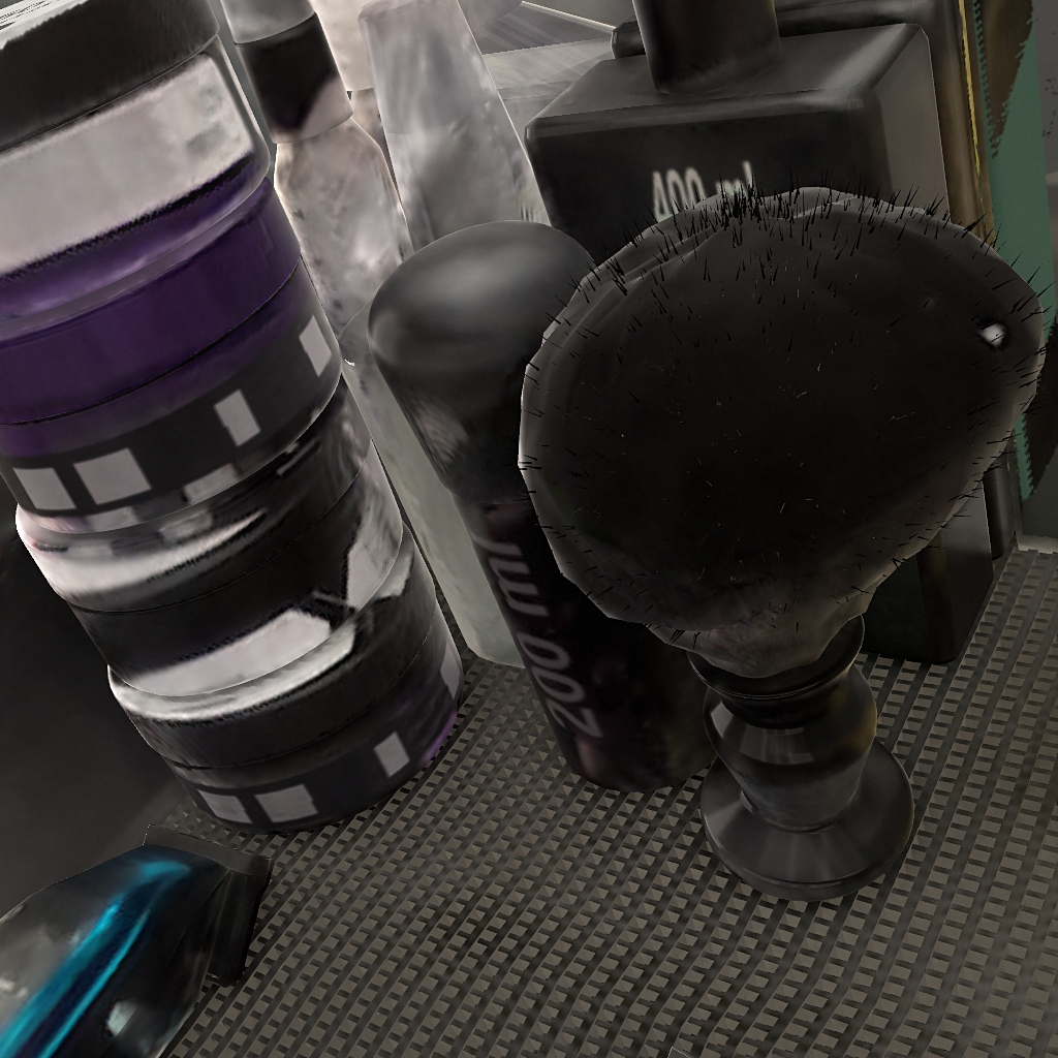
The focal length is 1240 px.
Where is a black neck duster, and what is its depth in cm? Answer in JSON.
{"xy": [694, 446], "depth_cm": 18.4}
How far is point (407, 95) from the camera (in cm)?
29.9
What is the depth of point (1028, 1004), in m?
0.243
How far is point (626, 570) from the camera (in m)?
0.196
